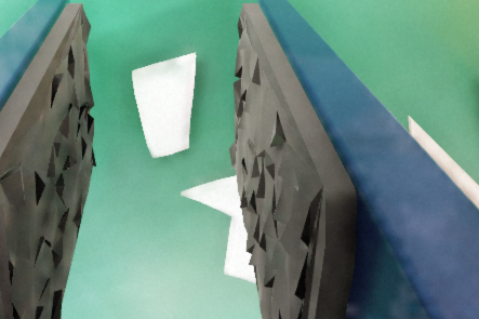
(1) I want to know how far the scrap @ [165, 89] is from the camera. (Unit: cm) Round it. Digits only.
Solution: 10
